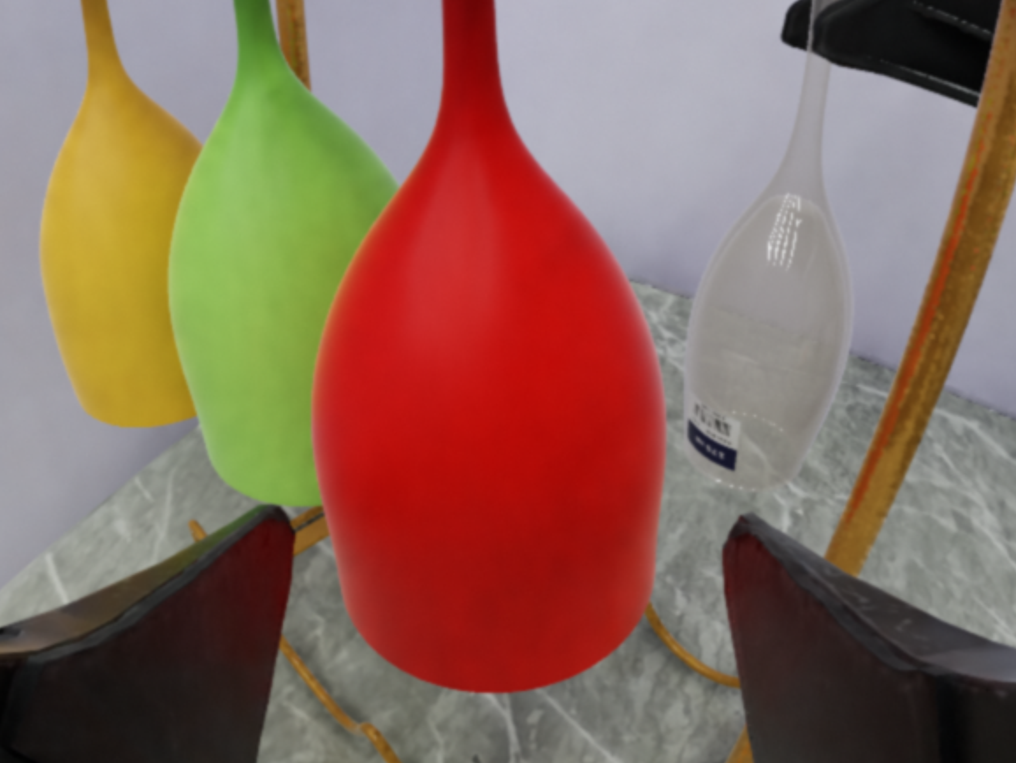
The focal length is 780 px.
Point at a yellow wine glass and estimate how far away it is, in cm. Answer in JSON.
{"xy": [139, 382], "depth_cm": 23.5}
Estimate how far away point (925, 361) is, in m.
0.132
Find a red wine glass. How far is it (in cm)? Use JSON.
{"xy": [486, 354], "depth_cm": 12.5}
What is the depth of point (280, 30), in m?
0.229
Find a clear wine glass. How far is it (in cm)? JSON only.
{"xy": [758, 431], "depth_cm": 25.9}
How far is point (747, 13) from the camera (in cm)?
50.4
